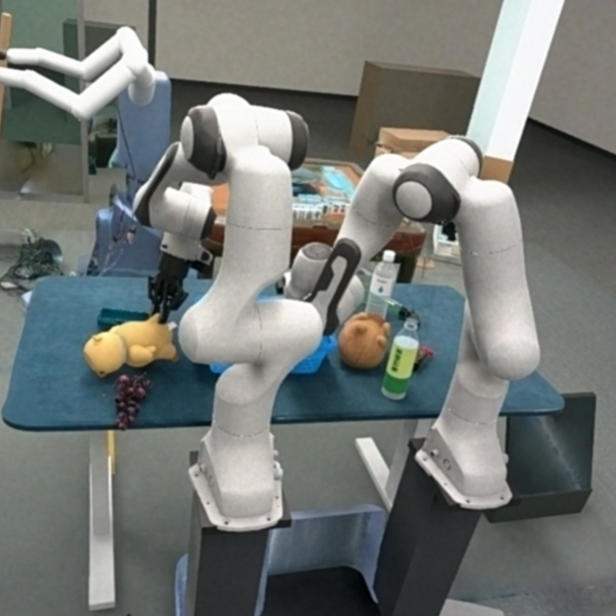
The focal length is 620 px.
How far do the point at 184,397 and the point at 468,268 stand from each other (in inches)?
28.31

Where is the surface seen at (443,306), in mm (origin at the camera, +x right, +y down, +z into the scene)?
(453, -6, 2107)

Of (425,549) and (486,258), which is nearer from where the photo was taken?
(486,258)

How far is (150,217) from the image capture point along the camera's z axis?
1.36m

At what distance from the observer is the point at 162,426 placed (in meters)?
1.38

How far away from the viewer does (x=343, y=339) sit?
5.392ft

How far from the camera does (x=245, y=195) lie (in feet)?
3.20

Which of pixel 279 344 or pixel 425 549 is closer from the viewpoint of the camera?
pixel 279 344

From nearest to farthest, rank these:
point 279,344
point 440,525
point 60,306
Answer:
point 279,344, point 440,525, point 60,306

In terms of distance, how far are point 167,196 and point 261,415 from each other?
1.779 feet

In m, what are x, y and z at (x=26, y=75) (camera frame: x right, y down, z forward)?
(-1.003, -0.829, 2.225)

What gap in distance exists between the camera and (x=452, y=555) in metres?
1.48

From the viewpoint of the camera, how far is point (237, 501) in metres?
1.12

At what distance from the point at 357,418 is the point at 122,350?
0.59 m

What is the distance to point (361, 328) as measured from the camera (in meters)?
1.62

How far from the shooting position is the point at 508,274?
3.708 ft

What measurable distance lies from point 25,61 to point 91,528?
6.374 feet
